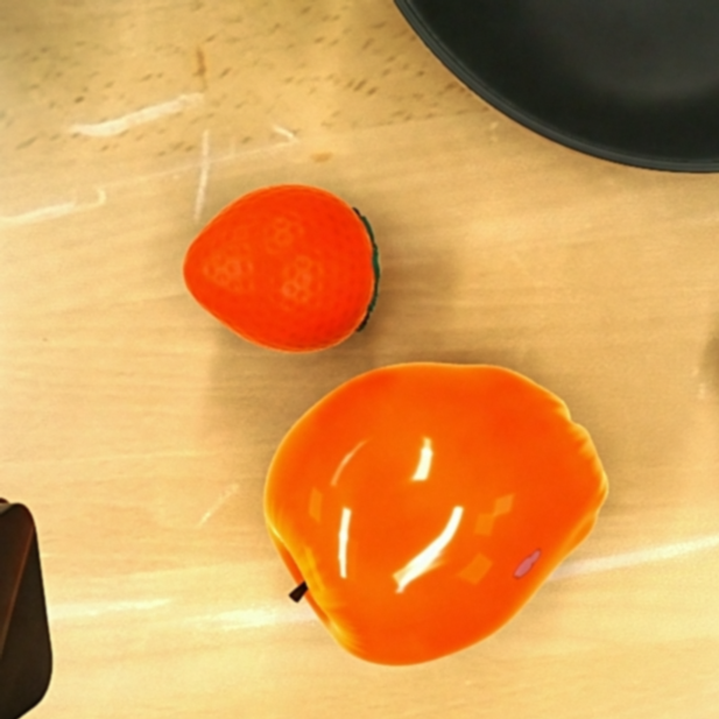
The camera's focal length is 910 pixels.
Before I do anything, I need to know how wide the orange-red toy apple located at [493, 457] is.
79 millimetres
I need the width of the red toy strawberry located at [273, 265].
48 millimetres
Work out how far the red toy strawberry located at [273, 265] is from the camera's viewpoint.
229 millimetres
